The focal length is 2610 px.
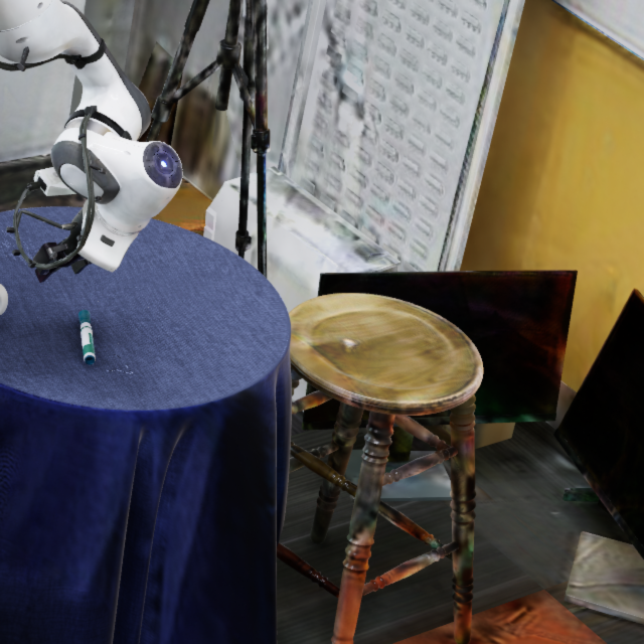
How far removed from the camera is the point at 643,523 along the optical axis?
478.0cm

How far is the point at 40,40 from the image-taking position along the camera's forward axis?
3.509m

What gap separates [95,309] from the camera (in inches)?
161.03

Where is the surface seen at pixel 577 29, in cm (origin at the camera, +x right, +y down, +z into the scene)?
(49.9, -57.2, 511.3)

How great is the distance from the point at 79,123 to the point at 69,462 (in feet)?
1.767

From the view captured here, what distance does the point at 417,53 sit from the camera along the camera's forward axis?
5.156 meters

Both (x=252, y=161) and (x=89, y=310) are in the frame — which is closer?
(x=89, y=310)

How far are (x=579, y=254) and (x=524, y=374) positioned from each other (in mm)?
339

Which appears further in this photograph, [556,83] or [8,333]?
[556,83]

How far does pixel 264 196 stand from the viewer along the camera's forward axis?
4.693 m

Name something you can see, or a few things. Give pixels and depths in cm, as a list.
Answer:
- marker (86,345): 396.4 cm
- stool (421,347): 444.2 cm

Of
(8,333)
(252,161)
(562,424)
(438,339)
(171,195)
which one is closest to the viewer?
(171,195)

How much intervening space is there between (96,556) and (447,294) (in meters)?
1.197

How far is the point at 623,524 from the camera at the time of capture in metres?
4.827

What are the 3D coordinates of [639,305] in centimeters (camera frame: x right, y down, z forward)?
(59.3, -3.1, 488.7)

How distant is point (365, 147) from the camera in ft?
17.521

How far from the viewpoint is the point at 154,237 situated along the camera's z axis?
4316 millimetres

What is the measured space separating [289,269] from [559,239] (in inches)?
21.90
